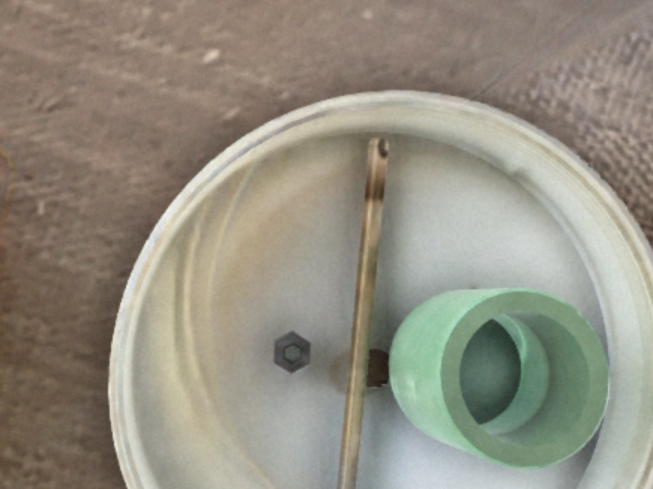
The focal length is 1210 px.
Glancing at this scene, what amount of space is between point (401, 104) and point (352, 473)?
0.214ft

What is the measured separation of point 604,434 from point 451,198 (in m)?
0.052

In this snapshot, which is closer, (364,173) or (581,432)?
(581,432)

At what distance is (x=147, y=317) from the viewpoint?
8.45 inches

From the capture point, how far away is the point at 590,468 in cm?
22.3

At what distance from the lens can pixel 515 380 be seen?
0.224 m

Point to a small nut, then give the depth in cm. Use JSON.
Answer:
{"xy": [293, 339], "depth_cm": 21.3}

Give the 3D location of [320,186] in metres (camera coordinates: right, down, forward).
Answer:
(-0.001, -0.011, 0.220)

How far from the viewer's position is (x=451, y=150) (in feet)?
0.729

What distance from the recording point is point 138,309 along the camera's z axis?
8.28 inches

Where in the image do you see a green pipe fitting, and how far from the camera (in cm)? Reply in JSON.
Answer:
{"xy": [557, 390], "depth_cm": 20.4}

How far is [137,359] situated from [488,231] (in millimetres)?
68

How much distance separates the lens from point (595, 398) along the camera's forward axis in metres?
0.191

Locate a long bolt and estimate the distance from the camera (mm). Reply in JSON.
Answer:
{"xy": [367, 264], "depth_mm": 215}

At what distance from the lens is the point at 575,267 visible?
0.737 ft

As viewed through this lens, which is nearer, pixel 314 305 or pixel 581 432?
pixel 581 432

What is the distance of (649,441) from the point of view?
0.675 feet

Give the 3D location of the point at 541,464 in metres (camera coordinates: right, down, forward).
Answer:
(0.033, 0.034, 0.189)

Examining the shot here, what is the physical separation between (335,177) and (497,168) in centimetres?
3.0
